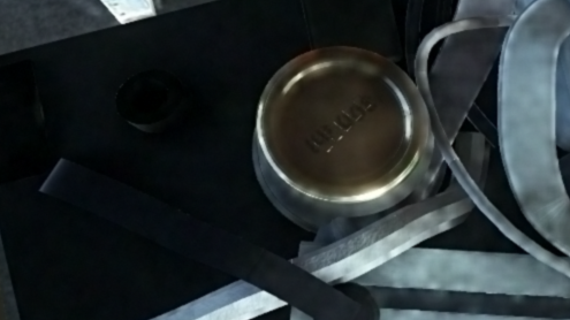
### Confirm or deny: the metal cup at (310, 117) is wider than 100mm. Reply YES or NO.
NO

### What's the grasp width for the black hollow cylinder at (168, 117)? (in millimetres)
29mm

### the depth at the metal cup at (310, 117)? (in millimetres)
373mm

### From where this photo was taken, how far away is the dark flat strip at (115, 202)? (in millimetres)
403mm

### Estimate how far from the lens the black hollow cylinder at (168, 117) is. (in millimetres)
430mm

